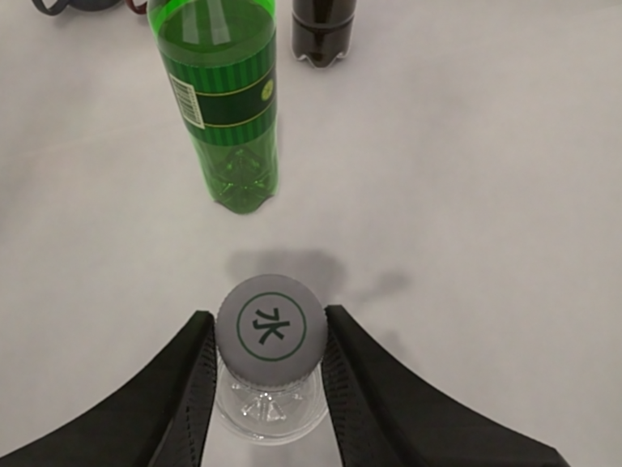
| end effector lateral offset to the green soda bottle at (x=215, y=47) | Left 0.022 meters. |
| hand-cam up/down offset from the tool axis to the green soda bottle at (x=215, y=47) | Up 0.089 meters. |
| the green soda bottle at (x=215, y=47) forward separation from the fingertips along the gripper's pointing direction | 0.086 meters. |
